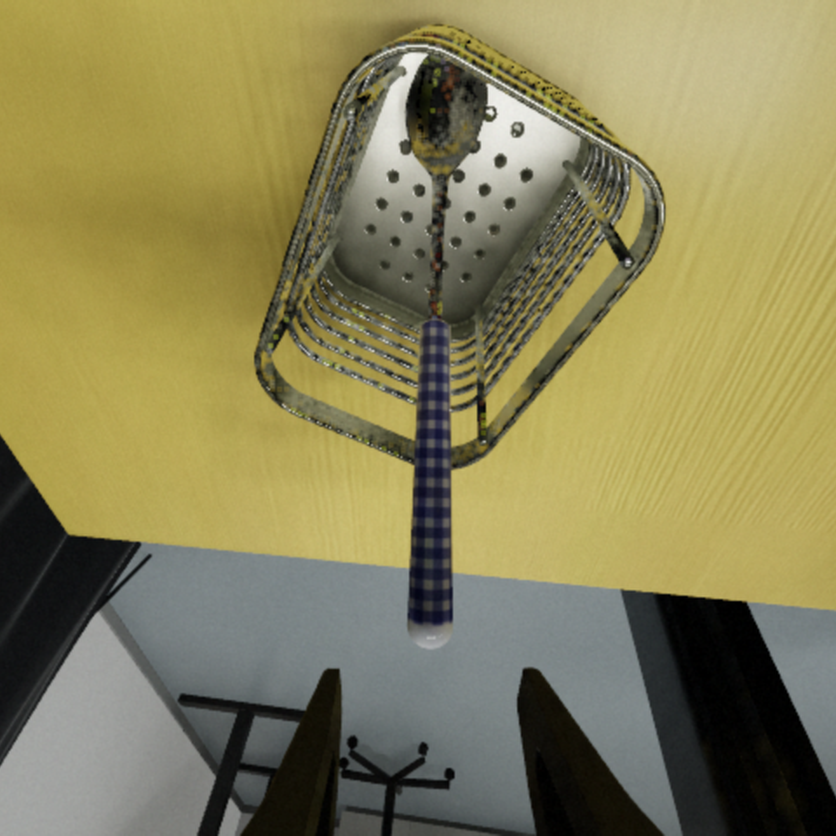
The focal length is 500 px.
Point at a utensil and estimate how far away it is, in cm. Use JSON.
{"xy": [441, 143], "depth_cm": 16.7}
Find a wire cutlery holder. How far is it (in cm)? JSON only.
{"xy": [526, 128], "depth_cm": 17.7}
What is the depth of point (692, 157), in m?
0.186
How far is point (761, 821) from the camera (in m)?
0.413
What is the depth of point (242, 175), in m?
0.210
